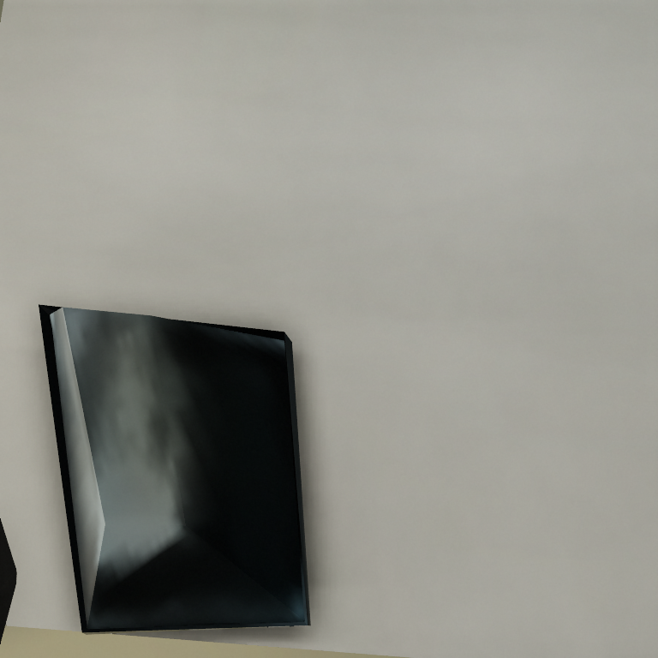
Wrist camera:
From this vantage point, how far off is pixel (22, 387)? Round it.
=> 17 centimeters
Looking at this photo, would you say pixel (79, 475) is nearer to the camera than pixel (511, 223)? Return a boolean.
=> true
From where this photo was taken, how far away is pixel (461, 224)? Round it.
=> 17 centimeters
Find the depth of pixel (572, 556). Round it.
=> 16 centimeters
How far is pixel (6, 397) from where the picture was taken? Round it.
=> 17 centimeters
